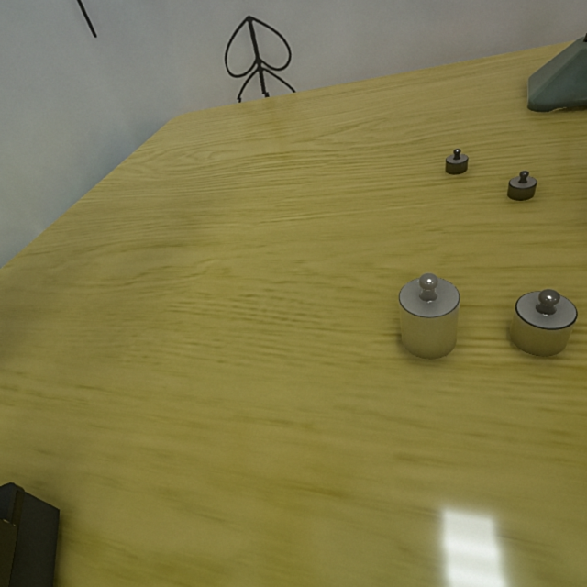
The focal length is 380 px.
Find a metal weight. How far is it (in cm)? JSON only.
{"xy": [526, 191], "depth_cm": 21.8}
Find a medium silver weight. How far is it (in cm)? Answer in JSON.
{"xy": [541, 318], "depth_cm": 14.3}
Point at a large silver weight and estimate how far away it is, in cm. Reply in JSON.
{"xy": [426, 304], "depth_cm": 14.8}
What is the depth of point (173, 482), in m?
0.149
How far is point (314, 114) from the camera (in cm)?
41.8
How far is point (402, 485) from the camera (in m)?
0.129
